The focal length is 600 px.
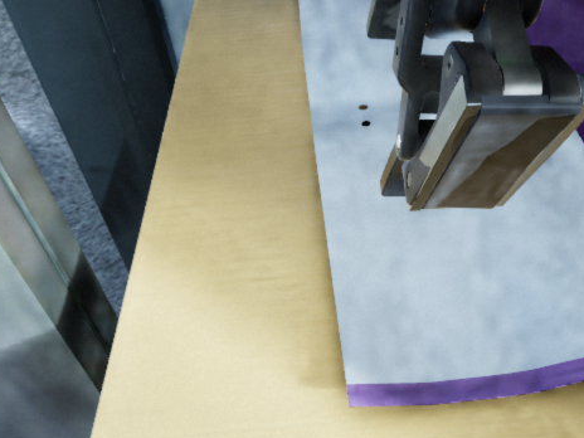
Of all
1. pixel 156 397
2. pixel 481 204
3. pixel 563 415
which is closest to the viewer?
pixel 481 204

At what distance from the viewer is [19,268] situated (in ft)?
1.148

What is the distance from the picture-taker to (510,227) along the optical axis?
37.3 centimetres

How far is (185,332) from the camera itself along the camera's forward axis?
1.152 feet

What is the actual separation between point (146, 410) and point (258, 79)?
0.298 metres

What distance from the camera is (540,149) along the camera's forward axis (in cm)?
14.5

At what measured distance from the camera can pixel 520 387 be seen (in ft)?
0.994

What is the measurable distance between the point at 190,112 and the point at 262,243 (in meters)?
0.161

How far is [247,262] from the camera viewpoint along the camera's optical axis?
1.250 feet

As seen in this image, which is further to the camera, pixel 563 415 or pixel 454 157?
pixel 563 415

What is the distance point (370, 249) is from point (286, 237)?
0.056m

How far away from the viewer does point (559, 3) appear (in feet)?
1.777

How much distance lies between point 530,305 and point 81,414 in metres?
0.342

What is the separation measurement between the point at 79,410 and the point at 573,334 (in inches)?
14.01

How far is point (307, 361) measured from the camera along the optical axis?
0.330 meters

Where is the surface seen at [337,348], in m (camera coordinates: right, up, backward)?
(0.026, -0.070, -0.334)

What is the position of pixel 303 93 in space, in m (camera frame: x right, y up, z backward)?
(0.010, 0.106, -0.497)

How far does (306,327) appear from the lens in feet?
1.130

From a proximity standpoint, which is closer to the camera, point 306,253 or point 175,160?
point 306,253

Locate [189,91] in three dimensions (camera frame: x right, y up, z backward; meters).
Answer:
(-0.088, 0.111, -0.516)

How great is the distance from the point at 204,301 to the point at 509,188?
0.236m

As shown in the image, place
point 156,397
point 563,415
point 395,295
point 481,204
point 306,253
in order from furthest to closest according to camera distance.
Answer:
point 306,253 → point 395,295 → point 156,397 → point 563,415 → point 481,204
